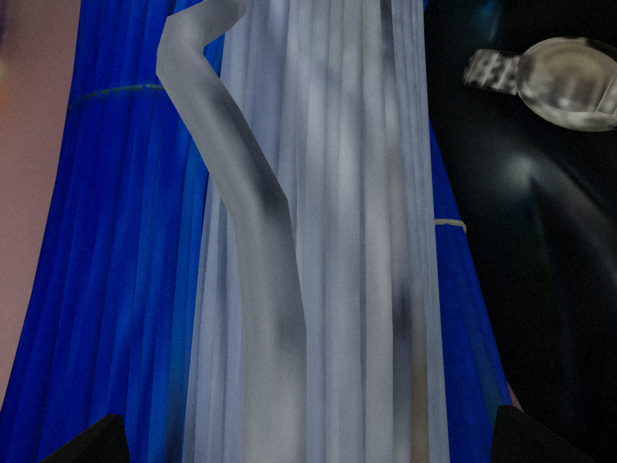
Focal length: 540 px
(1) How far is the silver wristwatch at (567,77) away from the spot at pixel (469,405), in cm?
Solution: Around 9.8 cm
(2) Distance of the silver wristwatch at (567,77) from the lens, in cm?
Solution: Around 15.7 cm
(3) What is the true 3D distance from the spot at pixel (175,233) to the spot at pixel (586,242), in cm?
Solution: Around 12.0 cm
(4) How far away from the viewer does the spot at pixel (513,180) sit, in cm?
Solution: Around 17.0 cm
